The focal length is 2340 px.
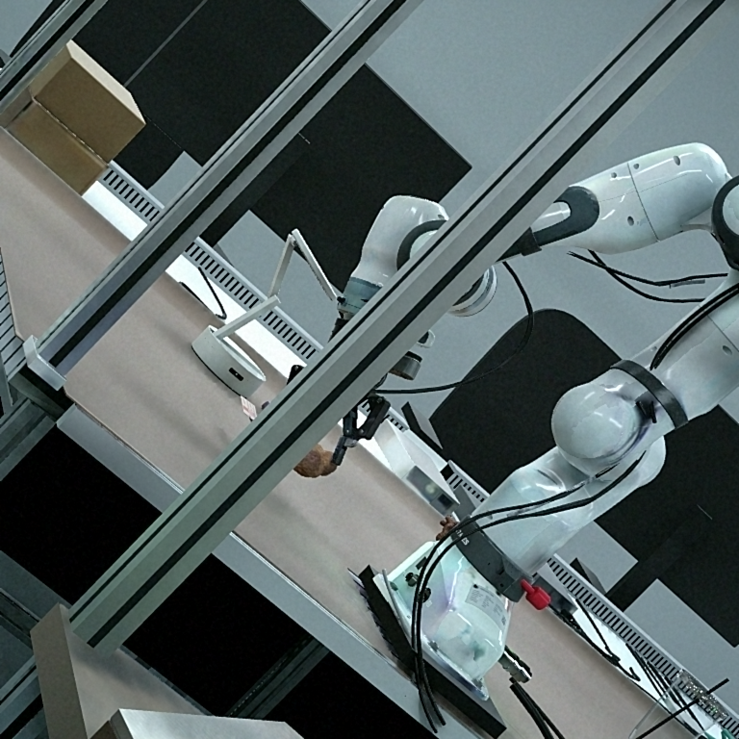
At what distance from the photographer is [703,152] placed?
2924 mm

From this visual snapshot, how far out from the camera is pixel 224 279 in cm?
427.8

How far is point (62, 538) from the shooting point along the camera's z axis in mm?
3974

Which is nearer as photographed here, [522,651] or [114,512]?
[522,651]

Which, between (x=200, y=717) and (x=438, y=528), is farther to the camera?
(x=438, y=528)

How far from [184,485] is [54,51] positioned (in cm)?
116.4

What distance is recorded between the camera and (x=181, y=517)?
194.0 centimetres

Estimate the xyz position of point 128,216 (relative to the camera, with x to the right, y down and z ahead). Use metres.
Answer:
(-0.424, -0.270, 4.115)

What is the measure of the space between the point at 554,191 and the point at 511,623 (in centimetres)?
190.2

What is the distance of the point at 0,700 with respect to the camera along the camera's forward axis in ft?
6.614

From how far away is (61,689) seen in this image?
6.115ft

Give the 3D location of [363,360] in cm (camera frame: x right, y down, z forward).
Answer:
(-0.5, -0.8, 192.2)

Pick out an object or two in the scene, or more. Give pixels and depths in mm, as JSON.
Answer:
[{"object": "carton", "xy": [59, 90], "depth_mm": 3696}, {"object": "white round stand", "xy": [226, 358], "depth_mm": 3404}]

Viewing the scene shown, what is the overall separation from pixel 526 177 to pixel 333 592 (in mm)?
1043

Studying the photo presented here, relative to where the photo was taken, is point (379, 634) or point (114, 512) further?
point (114, 512)

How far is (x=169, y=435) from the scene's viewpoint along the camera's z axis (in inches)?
111.08

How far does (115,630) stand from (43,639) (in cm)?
6.1

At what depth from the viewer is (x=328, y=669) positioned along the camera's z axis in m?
4.178
